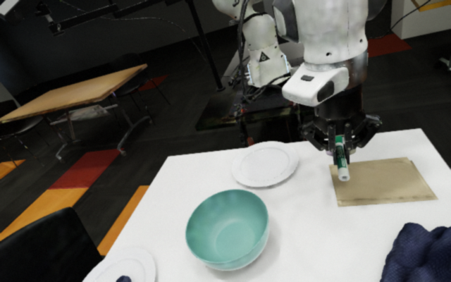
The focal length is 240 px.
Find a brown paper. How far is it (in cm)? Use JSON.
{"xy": [383, 175], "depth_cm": 52.7}
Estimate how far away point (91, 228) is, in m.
1.81
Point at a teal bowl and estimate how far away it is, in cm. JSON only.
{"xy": [235, 219], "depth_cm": 55.2}
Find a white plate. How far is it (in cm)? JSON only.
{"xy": [280, 159], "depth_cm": 67.6}
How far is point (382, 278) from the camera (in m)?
0.37
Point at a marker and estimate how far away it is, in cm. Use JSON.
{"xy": [343, 166], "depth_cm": 45.3}
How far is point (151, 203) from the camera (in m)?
0.70
